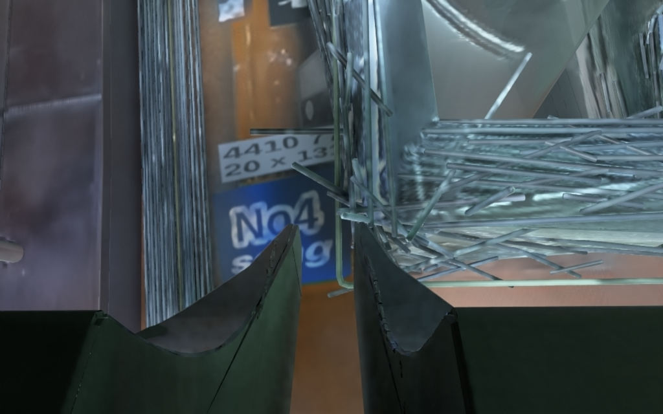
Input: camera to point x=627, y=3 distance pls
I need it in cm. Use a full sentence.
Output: The camera's distance to point x=627, y=3 comes out to 22.8 centimetres.
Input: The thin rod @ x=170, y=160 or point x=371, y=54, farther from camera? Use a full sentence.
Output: Comparing the thin rod @ x=170, y=160 with point x=371, y=54, the object at greater depth is the thin rod @ x=170, y=160.
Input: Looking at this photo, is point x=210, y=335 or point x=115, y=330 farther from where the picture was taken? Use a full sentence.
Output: Between point x=210, y=335 and point x=115, y=330, the object deeper in the scene is point x=210, y=335.
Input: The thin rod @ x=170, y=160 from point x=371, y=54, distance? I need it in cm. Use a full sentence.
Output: The distance separating the thin rod @ x=170, y=160 and point x=371, y=54 is roughly 25.4 centimetres.
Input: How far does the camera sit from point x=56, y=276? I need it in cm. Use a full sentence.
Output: From the look of it, point x=56, y=276 is 34.2 centimetres from the camera.
